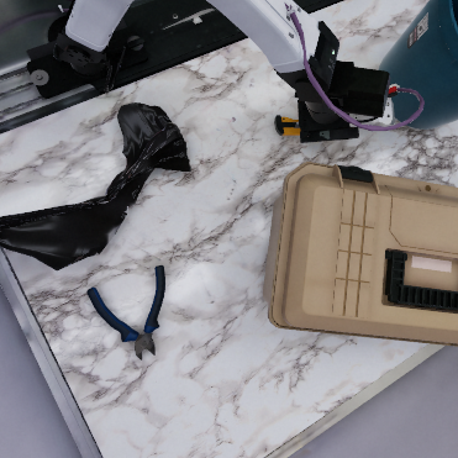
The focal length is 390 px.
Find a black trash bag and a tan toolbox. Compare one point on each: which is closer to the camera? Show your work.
Black trash bag: pixel (90, 230), depth ≈ 62.4 cm
Tan toolbox: pixel (361, 273), depth ≈ 52.7 cm
Comparison: 52.7 < 62.4
Closer: tan toolbox
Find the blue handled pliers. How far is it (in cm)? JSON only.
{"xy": [126, 331], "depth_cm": 64.2}
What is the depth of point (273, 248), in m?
0.671
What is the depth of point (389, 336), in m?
0.548
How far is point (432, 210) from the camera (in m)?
0.563
